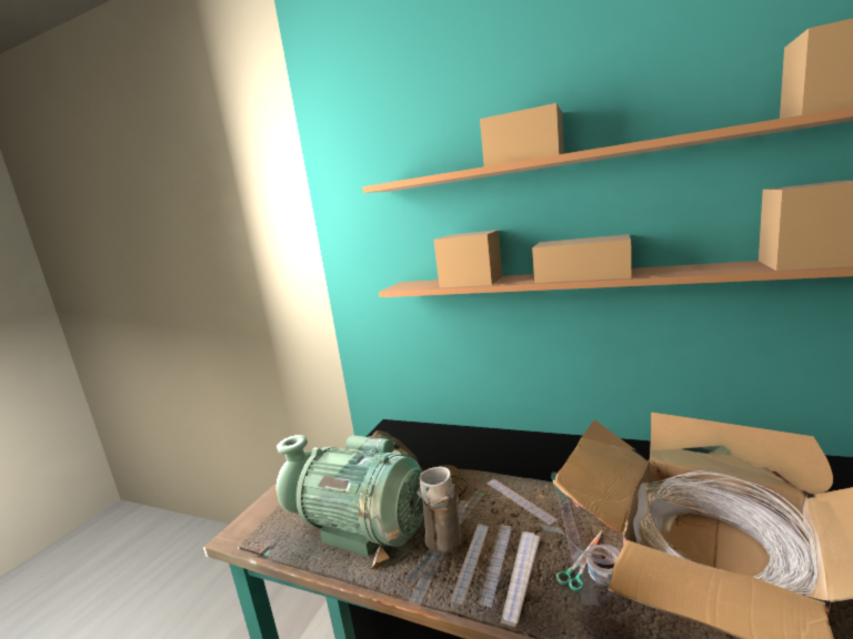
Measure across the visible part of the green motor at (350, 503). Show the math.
True span ≈ 27.5 cm
Edge pixels: (350, 436), (350, 551)
Apparent span = 551 − 436 = 115 px
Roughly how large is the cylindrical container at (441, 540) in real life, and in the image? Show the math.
True span ≈ 18.7 cm
Edge pixels: (432, 468), (445, 552)
Apparent span = √((445 − 432)² + (552 − 468)²) = 85 px
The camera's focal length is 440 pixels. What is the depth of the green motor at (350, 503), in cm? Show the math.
Distance = focal length × true span ÷ apparent span = 440 × 27.5 ÷ 115 = 105.2 cm
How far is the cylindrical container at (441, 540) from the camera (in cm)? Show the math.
Distance = focal length × true span ÷ apparent span = 440 × 18.7 ÷ 85 = 96.8 cm
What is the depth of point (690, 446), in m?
1.041
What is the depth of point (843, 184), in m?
1.123
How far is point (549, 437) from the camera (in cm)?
178.0
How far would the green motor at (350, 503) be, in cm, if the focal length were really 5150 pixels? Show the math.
Distance = focal length × true span ÷ apparent span = 5150 × 27.5 ÷ 115 = 1231.5 cm
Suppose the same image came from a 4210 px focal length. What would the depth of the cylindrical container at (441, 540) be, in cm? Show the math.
Distance = focal length × true span ÷ apparent span = 4210 × 18.7 ÷ 85 = 926.2 cm
